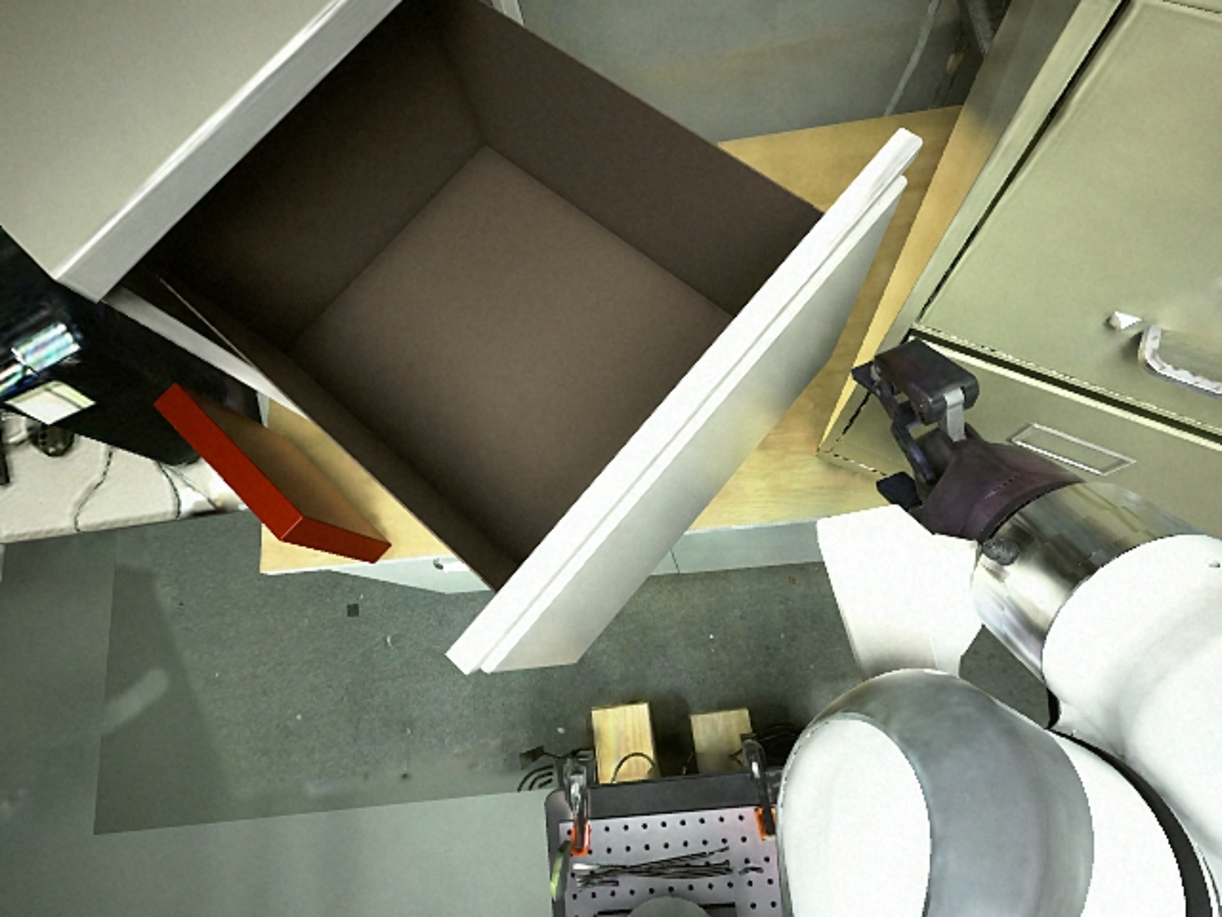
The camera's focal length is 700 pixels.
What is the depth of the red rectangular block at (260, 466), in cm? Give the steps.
Actual size ≈ 31.7 cm
Opposite edges: (175, 382), (353, 559)
Size in the image = √((353 − 175)² + (559 − 382)²) = 251 px
Distance from the camera = focal length × actual size / size in the image = 700 × 31.7 / 251 = 88.4 cm
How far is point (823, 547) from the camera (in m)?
0.31
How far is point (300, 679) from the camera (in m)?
1.92
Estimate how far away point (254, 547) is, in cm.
203.4
